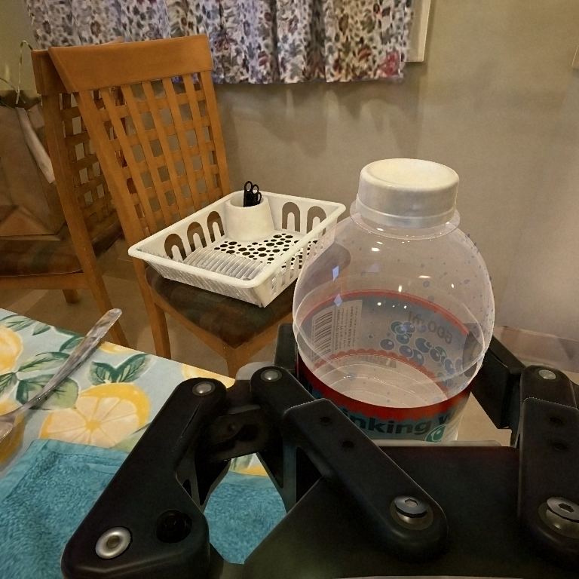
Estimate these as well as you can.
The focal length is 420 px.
Query: Which of the two, the spot at <252, 298> or the spot at <391, 552>, is further from the camera?
Result: the spot at <252, 298>
Query: Work out how far the white dish rack at pixel <217, 276> is from the camera's viewpoint. Answer in inches.
Result: It's roughly 32.4 inches from the lens.
Query: Along the viewing direction, how far away is the spot at <8, 127> in inches?
Result: Close to 44.1 inches.
Query: I wonder if the spot at <218, 357> is further away from the camera than the chair at pixel <90, 73>. Return a boolean.
Result: True
Query: Could you check if the spot at <285, 314> is closer to the camera than 20 inches? Return a boolean.
Result: False
Query: Could you estimate how far the spot at <60, 310> is from the camera in inches?
Result: 68.4 inches or so.
Query: Estimate the distance that separates the white dish rack at pixel <217, 276> and the chair at pixel <90, 73>. Answer in inches.
Result: They're about 21.4 inches apart.
Query: How far back from the lens is the spot at <409, 552> in inches?
Result: That's 2.6 inches.
